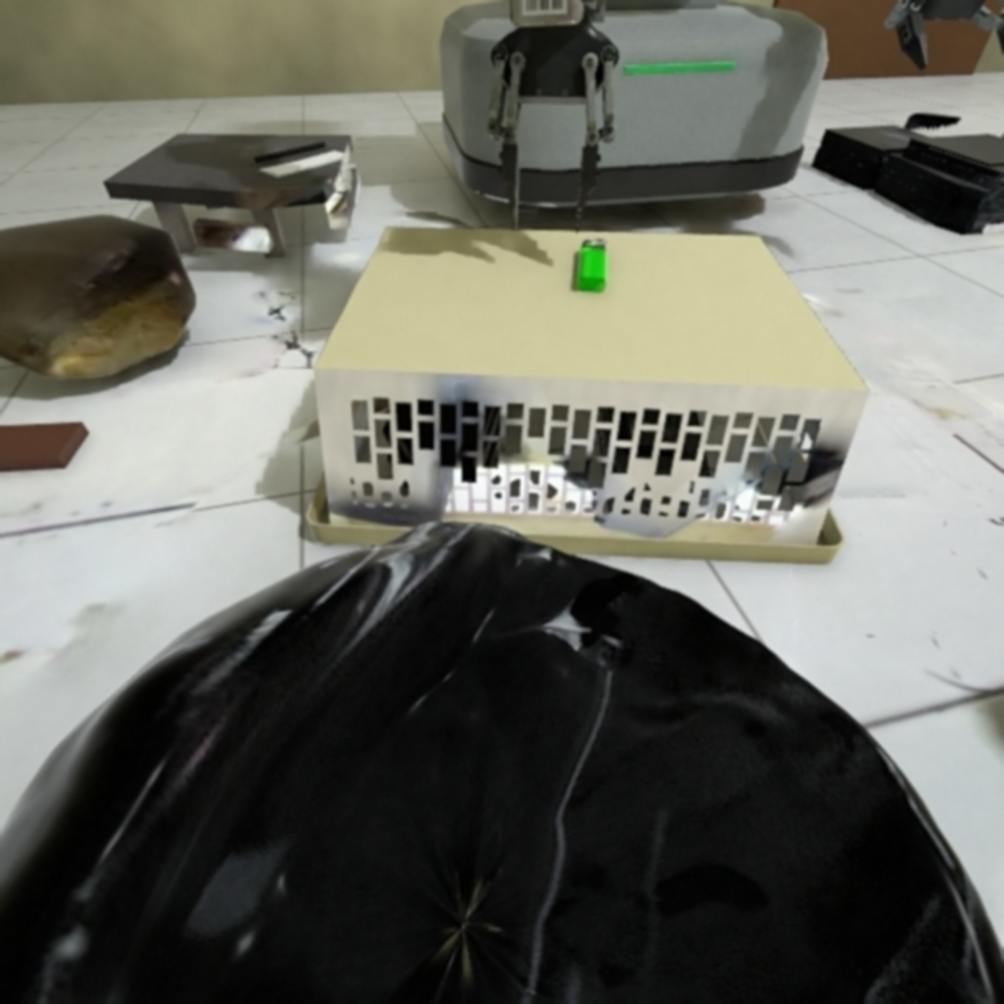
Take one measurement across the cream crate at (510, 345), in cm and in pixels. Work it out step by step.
True size ≈ 35.7 cm
Edges: (313, 379), (865, 404)
Apparent size = √((865 - 313)² + (404 - 379)²) = 553 px
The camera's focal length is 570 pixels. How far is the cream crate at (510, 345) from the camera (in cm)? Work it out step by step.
Distance from the camera = focal length · true size / apparent size = 570 · 35.7 / 553 = 36.8 cm
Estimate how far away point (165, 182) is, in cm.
80.3
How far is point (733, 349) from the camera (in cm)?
39.4
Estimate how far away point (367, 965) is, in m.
0.20
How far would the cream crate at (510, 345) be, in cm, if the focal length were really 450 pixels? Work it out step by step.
Distance from the camera = focal length · true size / apparent size = 450 · 35.7 / 553 = 29.1 cm
